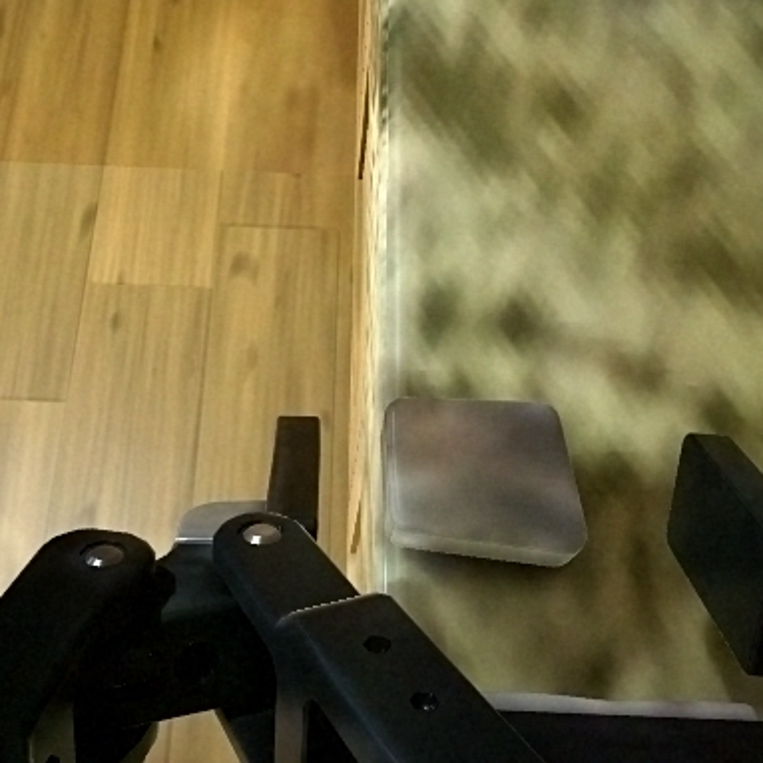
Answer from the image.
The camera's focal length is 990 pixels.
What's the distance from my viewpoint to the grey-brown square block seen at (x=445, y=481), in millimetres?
Roughly 185 millimetres from the viewpoint.
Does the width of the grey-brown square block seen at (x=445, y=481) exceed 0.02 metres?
yes
